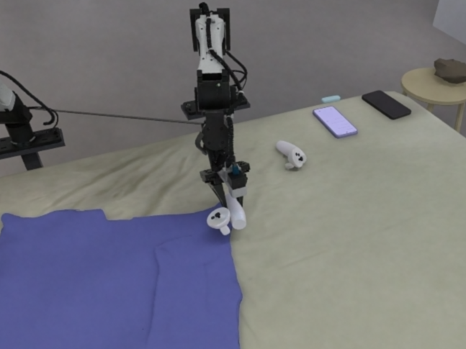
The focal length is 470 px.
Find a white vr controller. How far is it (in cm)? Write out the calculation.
Position in the image: (236, 214)
Endpoints: (218, 208), (242, 228)
Apparent size = √((242 - 218)² + (228 - 208)²) = 31 px
True size ≈ 6.8 cm
Distance from the camera = focal length × true size / apparent size = 470 × 6.8 / 31 = 103.1 cm
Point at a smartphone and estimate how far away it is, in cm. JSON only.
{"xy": [331, 113], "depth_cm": 145.2}
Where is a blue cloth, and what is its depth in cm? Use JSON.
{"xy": [50, 300], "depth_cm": 94.3}
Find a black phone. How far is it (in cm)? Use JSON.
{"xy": [376, 97], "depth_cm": 152.3}
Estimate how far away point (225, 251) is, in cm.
103.5
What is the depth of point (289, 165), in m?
1.246
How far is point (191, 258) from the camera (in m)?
1.015
